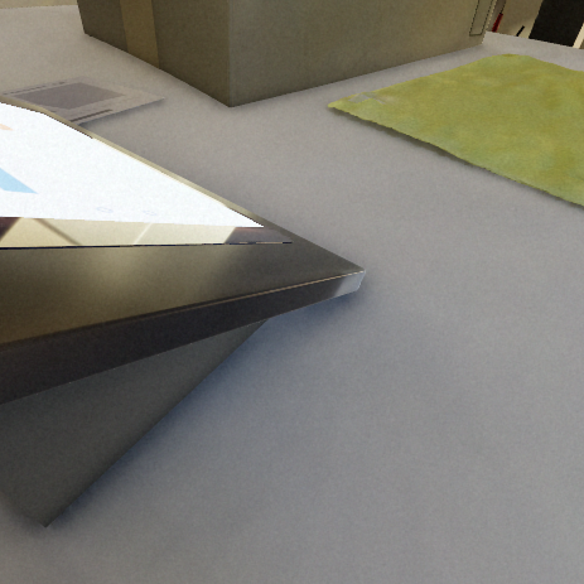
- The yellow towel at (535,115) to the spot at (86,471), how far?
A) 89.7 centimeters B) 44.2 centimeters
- B
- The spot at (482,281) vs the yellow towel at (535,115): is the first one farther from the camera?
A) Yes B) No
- B
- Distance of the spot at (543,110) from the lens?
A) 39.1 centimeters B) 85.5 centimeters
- A
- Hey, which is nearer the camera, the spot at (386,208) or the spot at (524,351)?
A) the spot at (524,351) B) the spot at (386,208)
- A
